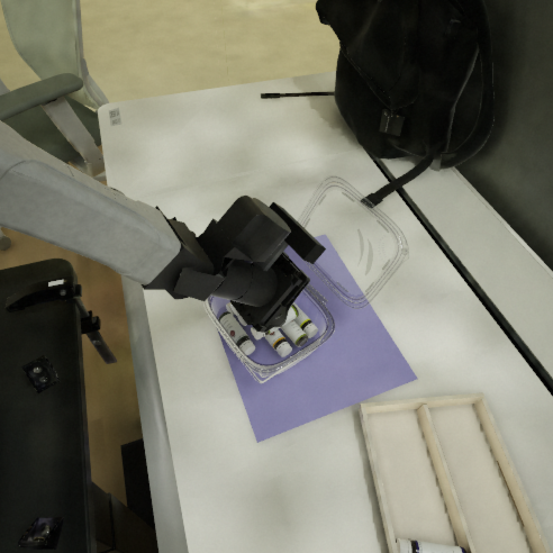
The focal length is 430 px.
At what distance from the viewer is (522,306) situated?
2.440 feet

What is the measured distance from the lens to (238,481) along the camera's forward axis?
0.56 metres

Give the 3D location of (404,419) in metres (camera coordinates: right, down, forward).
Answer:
(0.181, 0.204, 0.614)

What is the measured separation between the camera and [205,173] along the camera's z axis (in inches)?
37.45

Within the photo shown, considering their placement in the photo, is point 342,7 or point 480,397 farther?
point 342,7

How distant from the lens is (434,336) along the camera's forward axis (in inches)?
27.68

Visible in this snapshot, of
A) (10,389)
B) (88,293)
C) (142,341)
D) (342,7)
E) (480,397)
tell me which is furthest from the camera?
(88,293)

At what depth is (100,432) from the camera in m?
1.30

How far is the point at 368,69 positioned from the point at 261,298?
1.995 ft

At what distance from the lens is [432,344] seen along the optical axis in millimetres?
694

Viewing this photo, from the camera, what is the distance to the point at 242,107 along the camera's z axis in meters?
1.12

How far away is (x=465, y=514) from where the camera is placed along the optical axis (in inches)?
21.30

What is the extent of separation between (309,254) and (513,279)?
47.5cm

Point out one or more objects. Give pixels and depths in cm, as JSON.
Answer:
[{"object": "white bottle", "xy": [300, 336], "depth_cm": 66.5}, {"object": "black bag", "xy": [418, 46], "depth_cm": 81.3}, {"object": "clear plastic container", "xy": [348, 265], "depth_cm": 65.2}]

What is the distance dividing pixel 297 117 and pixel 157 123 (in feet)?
1.15

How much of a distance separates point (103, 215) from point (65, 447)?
344 millimetres

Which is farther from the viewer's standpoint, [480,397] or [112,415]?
[112,415]

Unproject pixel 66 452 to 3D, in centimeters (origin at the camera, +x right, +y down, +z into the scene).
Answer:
(-25.5, 21.4, 52.6)
